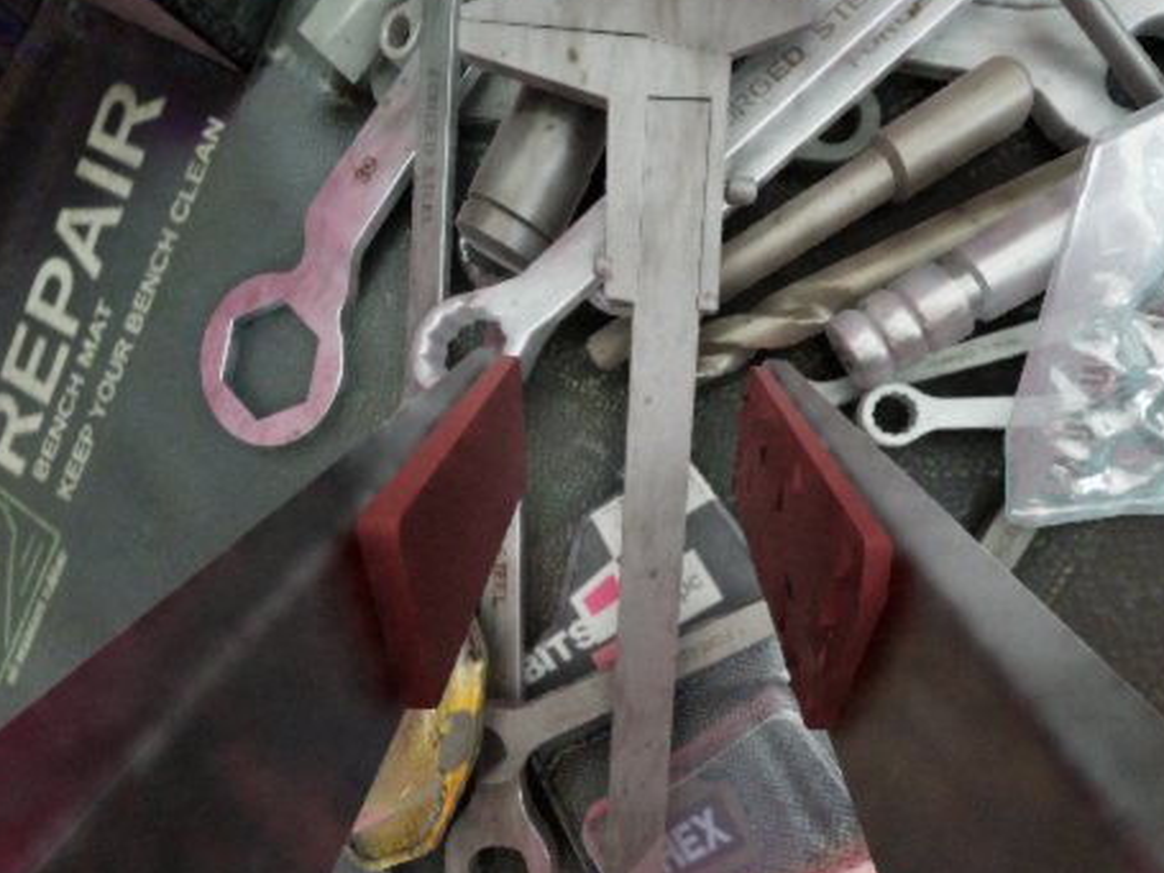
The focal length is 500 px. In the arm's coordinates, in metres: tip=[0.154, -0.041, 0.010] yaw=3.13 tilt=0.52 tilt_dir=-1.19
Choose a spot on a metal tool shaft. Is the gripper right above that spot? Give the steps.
Metal tool shaft: pixel (896, 147)
Going straight down, the gripper lands at: (668, 437)
Offset right in the image ≈ 0.050 m
Offset up in the image ≈ 0.072 m
Image right, in the arm's axes = (cos(yaw), sin(yaw)) = (cos(3.13), sin(3.13)) = (-1.000, 0.012)
Image up, in the arm's axes = (-sin(yaw), cos(yaw)) = (-0.012, -1.000)
Move = offset right × image right + offset up × image up = 0.050 × (-1.000, 0.012) + 0.072 × (-0.012, -1.000) = (-0.051, -0.071) m
New position = tip + move = (0.154, -0.041) + (-0.051, -0.071) = (0.103, -0.112) m
Distance to move = √((-0.051)² + (-0.071)²) = 0.087 m
Lined up (within 0.02 m)? 0.087 ≥ 0.02, so no
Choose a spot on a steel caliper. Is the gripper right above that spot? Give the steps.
Steel caliper: pixel (661, 241)
Going straight down, the gripper lands at: (668, 437)
Offset right in the image ≈ -0.003 m
Offset up in the image ≈ 0.046 m
Image right, in the arm's axes = (cos(yaw), sin(yaw)) = (cos(3.13), sin(3.13)) = (-1.000, 0.012)
Image up, in the arm's axes = (-sin(yaw), cos(yaw)) = (-0.012, -1.000)
Move = offset right × image right + offset up × image up = -0.003 × (-1.000, 0.012) + 0.046 × (-0.012, -1.000) = (0.002, -0.046) m
New position = tip + move = (0.154, -0.041) + (0.002, -0.046) = (0.156, -0.087) m
Distance to move = √(0.002² + (-0.046)²) = 0.046 m
Lined up (within 0.02 m)? 0.046 ≥ 0.02, so no
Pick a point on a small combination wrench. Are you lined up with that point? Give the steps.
Small combination wrench: pixel (983, 408)
Going straight down, the gripper lands at: (668, 437)
Offset right in the image ≈ 0.074 m
Offset up in the image ≈ 0.011 m
Image right, in the arm's axes = (cos(yaw), sin(yaw)) = (cos(3.13), sin(3.13)) = (-1.000, 0.012)
Image up, in the arm's axes = (-sin(yaw), cos(yaw)) = (-0.012, -1.000)
Move = offset right × image right + offset up × image up = 0.074 × (-1.000, 0.012) + 0.011 × (-0.012, -1.000) = (-0.074, -0.010) m
New position = tip + move = (0.154, -0.041) + (-0.074, -0.010) = (0.080, -0.051) m
Distance to move = √((-0.074)² + (-0.010)²) = 0.075 m
Lined up (within 0.02 m)? 0.075 ≥ 0.02, so no
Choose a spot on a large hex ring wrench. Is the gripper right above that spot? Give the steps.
Large hex ring wrench: pixel (379, 152)
Going straight down, the gripper lands at: (668, 437)
Offset right in the image ≈ -0.096 m
Offset up in the image ≈ 0.086 m
Image right, in the arm's axes = (cos(yaw), sin(yaw)) = (cos(3.13), sin(3.13)) = (-1.000, 0.012)
Image up, in the arm's axes = (-sin(yaw), cos(yaw)) = (-0.012, -1.000)
Move = offset right × image right + offset up × image up = -0.096 × (-1.000, 0.012) + 0.086 × (-0.012, -1.000) = (0.095, -0.087) m
New position = tip + move = (0.154, -0.041) + (0.095, -0.087) = (0.249, -0.128) m
Distance to move = √(0.095² + (-0.087)²) = 0.129 m
Lined up (within 0.02 m)? 0.129 ≥ 0.02, so no
